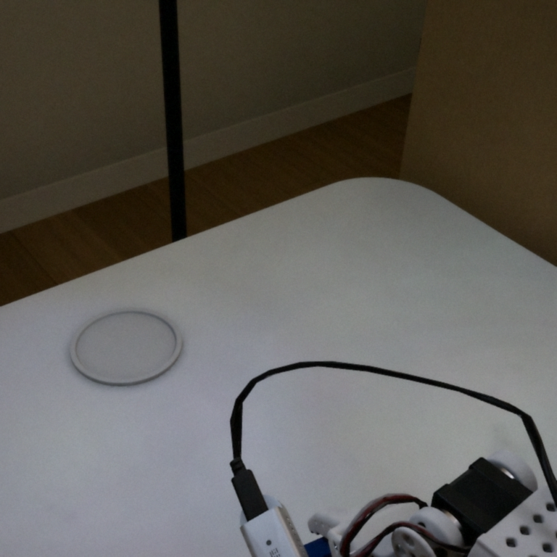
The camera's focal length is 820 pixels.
Point (x=136, y=128) and the coaster at pixel (x=102, y=338) sit about 1.60 m from each other.
Straight-line distance, point (x=514, y=219) to point (x=514, y=509): 0.62 m.
The camera sees the coaster at pixel (x=102, y=338) at a depth of 0.74 m.
The estimated depth of point (x=514, y=509) from the camera is 0.31 m.
The estimated depth of point (x=51, y=19) from the camera is 1.94 m.
Seen from the camera, point (x=143, y=226) lies at a depth of 2.19 m.
